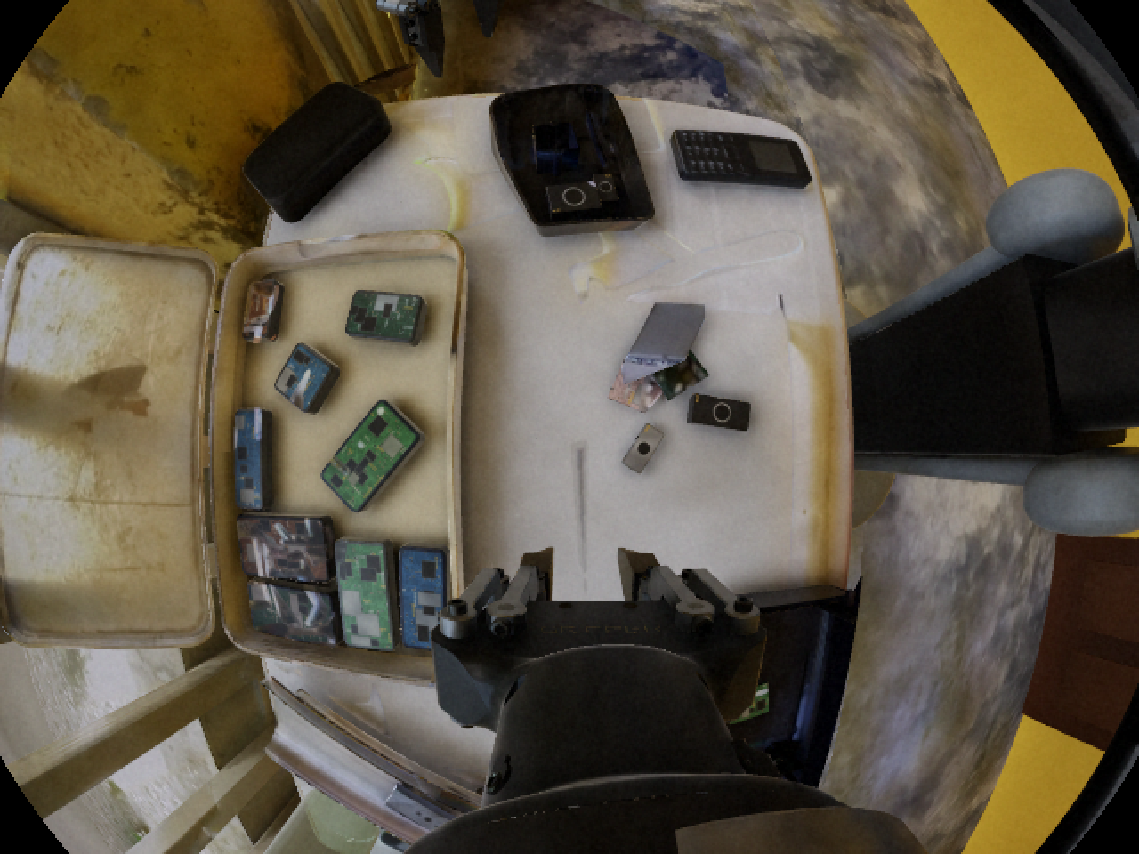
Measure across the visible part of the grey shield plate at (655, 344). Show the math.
Physical size ≈ 3.5 cm
Edges: (640, 332), (686, 355)
Size in the image = √((686 − 640)² + (355 − 332)²) = 51 px
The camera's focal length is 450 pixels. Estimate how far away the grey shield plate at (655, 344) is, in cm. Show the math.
Distance from the camera = focal length × physical size / size in the image = 450 × 3.5 / 51 = 30.9 cm
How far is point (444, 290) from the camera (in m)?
0.299
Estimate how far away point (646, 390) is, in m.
0.301
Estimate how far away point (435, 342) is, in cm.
29.7
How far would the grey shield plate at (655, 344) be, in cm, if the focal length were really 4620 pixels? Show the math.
Distance from the camera = focal length × physical size / size in the image = 4620 × 3.5 / 51 = 317.1 cm
